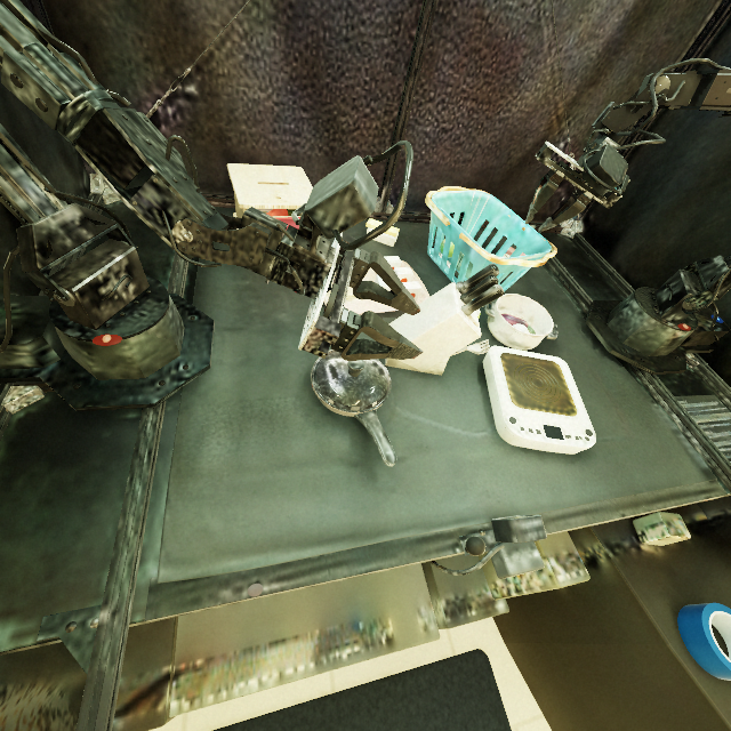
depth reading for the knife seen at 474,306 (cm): 47.8
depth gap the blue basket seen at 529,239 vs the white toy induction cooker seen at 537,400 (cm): 16.7
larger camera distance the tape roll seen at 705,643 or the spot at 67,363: tape roll seen at 705,643
